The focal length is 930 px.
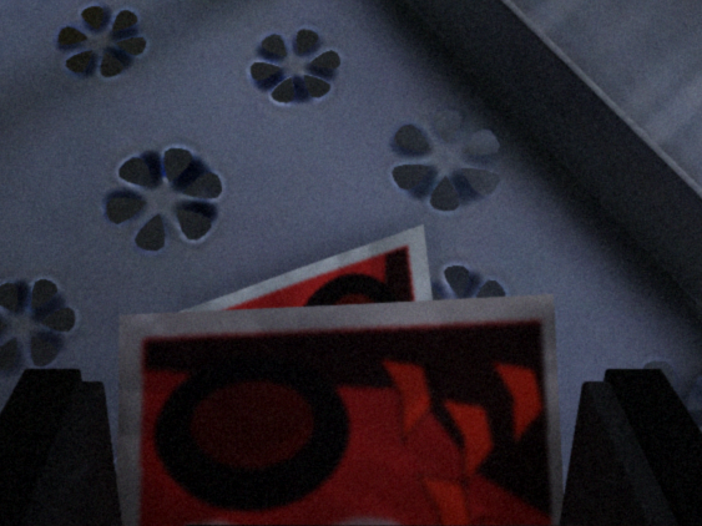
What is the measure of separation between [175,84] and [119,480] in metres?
0.14

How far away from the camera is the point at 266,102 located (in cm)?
23.2

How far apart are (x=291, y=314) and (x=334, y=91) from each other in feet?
0.39

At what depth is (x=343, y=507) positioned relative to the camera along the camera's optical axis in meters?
0.12

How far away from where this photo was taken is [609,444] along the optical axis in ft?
0.33

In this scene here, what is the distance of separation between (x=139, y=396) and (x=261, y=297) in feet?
0.28

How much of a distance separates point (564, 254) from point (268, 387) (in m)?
0.11

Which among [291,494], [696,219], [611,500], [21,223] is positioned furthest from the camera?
[21,223]

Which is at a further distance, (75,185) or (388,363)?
(75,185)

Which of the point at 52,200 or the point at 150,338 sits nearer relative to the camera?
the point at 150,338

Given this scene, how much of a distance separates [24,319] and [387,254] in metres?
0.08

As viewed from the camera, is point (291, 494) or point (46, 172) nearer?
point (291, 494)

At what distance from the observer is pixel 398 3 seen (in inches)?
9.63

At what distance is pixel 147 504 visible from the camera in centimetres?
12.1

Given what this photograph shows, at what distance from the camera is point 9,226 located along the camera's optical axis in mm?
217

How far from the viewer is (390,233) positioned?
0.720 ft

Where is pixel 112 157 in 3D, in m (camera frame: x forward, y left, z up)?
(0.225, 0.058, 0.026)

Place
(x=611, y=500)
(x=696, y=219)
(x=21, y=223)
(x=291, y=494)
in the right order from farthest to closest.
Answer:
1. (x=21, y=223)
2. (x=696, y=219)
3. (x=291, y=494)
4. (x=611, y=500)

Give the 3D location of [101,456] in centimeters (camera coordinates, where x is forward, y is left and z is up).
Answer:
(10.8, 2.9, -2.3)

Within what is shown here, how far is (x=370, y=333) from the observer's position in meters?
0.13

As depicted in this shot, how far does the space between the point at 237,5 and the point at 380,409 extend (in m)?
0.15

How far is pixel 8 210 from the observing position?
0.22 metres

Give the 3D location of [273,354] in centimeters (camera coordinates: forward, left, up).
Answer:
(12.6, 1.1, -1.2)
